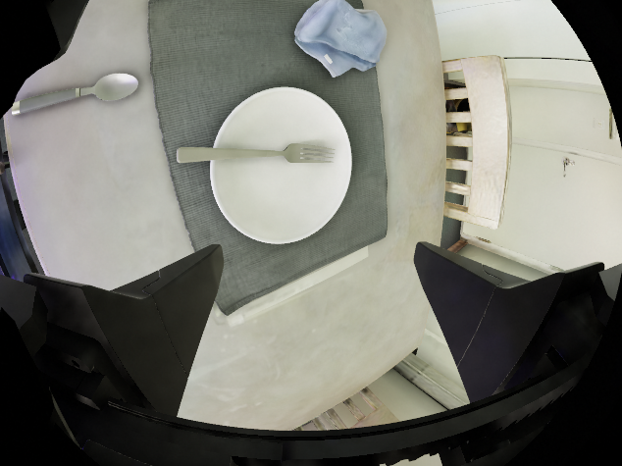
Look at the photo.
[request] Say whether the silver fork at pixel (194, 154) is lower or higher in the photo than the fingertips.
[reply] Higher.
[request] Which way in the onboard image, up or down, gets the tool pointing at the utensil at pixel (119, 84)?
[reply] Up.
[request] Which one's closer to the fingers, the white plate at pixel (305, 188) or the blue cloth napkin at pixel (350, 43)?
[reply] The white plate.
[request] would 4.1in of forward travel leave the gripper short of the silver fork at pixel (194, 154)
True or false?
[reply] True.
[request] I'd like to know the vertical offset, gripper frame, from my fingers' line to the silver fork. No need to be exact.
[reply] 1in up.
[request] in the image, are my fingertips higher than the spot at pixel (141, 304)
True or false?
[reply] True.
